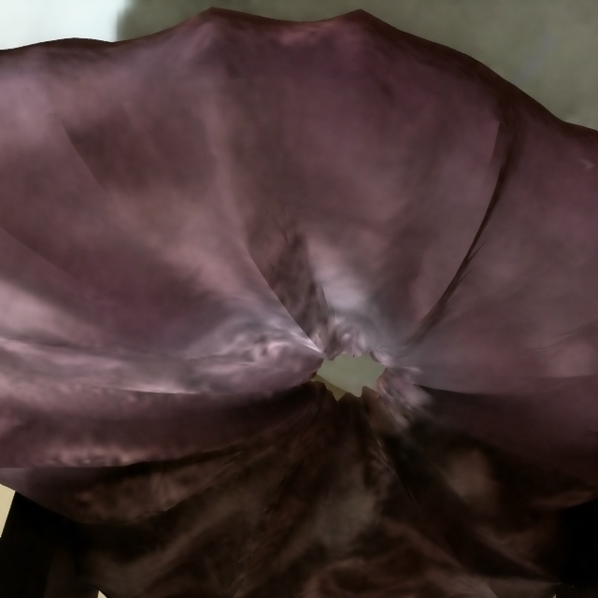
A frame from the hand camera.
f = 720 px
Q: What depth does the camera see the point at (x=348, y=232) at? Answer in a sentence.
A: It's roughly 6.0 centimetres from the lens.
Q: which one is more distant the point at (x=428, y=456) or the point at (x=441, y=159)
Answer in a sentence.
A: The point at (x=428, y=456) is farther.
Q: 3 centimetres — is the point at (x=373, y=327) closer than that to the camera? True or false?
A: False.
